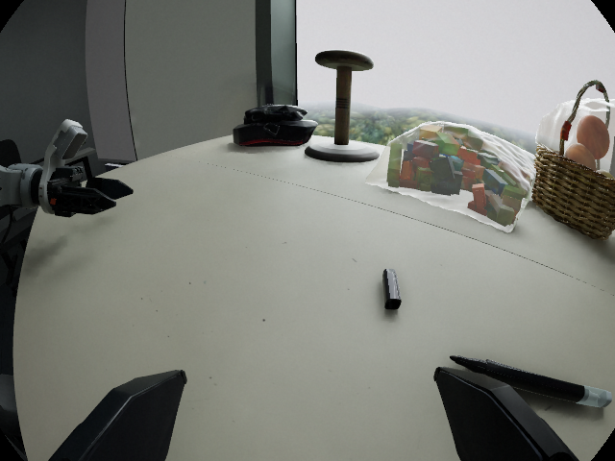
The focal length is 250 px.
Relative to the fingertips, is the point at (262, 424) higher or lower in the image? Lower.
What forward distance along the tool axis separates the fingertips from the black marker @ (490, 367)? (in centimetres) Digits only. 2.4
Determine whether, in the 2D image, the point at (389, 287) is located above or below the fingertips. Above.
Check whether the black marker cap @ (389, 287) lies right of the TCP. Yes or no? Yes.
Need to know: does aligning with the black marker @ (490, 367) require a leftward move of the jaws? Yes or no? No.
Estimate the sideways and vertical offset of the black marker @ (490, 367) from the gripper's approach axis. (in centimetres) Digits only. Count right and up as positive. [10.3, -3.1]
